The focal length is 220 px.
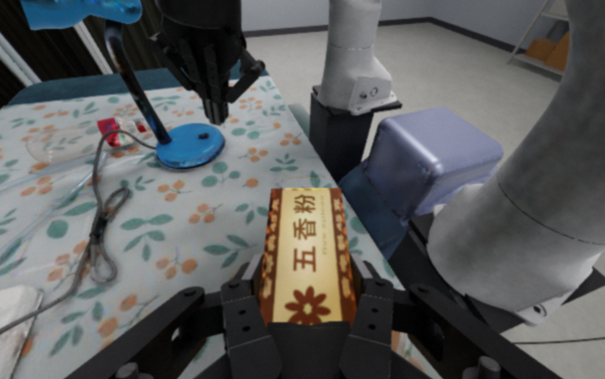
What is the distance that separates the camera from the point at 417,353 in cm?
25.2

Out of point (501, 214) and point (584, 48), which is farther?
point (501, 214)

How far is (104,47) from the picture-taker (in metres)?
1.204

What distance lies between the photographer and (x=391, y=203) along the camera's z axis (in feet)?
1.855

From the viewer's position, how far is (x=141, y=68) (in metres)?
1.375

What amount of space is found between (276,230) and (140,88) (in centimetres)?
40.2

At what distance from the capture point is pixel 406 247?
37.2cm

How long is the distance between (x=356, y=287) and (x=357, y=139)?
23.84 inches

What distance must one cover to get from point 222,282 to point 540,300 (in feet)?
1.238

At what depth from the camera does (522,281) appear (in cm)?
23.8

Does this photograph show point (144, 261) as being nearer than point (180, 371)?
No

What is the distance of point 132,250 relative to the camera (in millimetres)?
336

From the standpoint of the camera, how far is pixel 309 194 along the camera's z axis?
7.02 inches

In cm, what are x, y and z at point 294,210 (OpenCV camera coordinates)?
(-0.6, 1.6, 16.9)

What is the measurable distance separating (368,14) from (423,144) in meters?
0.287

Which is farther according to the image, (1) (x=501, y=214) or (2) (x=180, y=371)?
(1) (x=501, y=214)

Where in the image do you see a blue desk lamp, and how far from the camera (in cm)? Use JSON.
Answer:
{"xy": [117, 10], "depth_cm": 32.2}

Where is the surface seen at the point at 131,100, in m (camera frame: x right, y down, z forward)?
(-0.466, -0.241, 0.628)

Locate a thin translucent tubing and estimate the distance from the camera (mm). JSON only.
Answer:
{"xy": [9, 244], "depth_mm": 331}
